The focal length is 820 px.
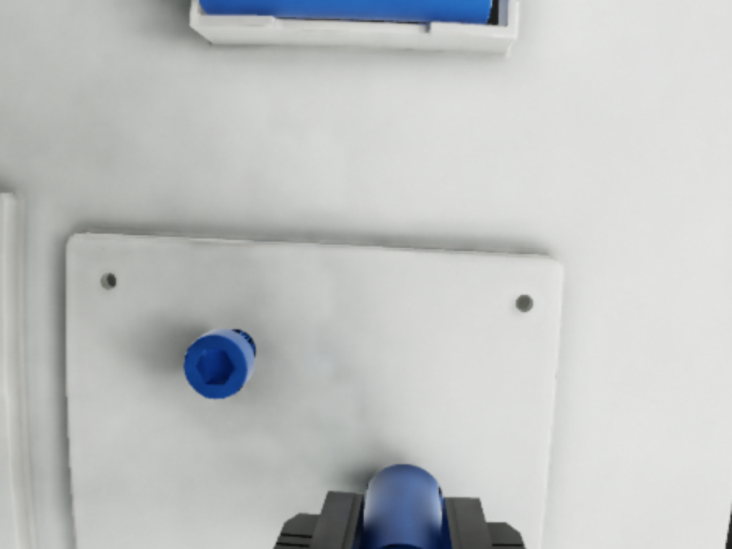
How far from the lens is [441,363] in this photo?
173 mm

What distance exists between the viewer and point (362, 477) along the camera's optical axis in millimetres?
177

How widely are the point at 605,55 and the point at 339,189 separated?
66 mm

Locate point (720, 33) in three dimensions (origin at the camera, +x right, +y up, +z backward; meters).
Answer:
(0.081, 0.055, -0.171)

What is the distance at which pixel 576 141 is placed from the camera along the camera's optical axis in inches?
6.89

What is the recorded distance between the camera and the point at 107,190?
18.2cm

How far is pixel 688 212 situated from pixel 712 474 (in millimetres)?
63

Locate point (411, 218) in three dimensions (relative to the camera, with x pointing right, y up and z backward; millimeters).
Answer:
(10, 12, -179)

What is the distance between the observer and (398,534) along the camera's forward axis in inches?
5.41

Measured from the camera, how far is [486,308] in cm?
17.2

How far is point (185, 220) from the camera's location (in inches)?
7.14

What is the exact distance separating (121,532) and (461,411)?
3.32 inches

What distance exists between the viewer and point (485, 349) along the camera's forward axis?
0.566 ft
